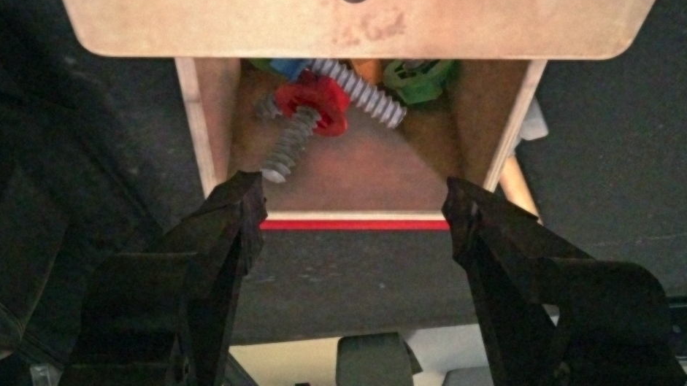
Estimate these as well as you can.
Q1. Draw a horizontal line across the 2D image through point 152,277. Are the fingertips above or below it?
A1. Above

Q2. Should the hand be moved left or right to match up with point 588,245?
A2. Right

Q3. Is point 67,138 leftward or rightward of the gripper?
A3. Left

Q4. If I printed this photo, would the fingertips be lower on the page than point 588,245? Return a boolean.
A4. False

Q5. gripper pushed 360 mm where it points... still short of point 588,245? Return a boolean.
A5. False

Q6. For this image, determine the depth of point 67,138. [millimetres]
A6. Approx. 290 mm

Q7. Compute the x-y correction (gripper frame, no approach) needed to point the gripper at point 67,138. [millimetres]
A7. 138 mm to the left, then 29 mm down

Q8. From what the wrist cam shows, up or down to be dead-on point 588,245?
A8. Down

